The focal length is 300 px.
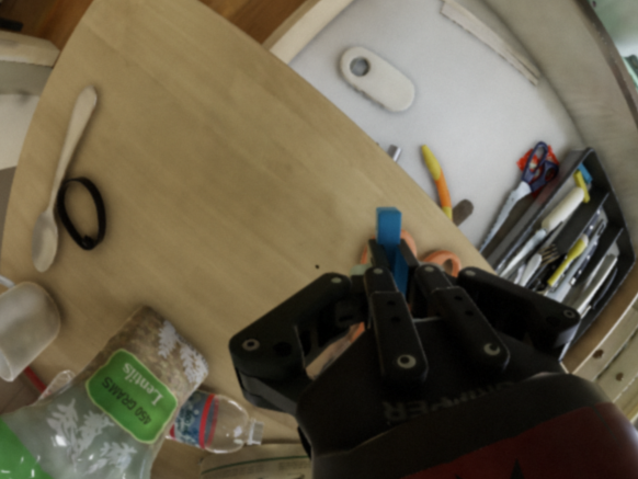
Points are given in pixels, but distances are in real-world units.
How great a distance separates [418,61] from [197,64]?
0.296 m

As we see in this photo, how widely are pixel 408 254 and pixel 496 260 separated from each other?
33.6 centimetres

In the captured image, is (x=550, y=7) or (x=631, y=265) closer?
(x=550, y=7)

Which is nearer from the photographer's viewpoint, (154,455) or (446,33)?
(154,455)

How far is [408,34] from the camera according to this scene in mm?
325

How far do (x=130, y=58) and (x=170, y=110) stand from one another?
61mm

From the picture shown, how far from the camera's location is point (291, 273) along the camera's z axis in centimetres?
22.8

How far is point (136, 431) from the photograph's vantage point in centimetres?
14.2

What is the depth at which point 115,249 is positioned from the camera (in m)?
0.223

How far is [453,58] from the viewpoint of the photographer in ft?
1.094

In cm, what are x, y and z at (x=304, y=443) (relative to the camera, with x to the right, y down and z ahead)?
(-0.4, 5.7, 7.0)

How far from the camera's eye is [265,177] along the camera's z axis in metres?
0.204

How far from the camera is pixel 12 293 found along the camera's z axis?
19.3cm

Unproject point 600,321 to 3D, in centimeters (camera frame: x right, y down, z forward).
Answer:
(59.7, 18.2, 42.0)

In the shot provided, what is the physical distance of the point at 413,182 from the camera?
20.5cm

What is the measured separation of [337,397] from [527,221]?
44.0 centimetres

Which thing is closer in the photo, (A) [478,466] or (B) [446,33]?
(A) [478,466]
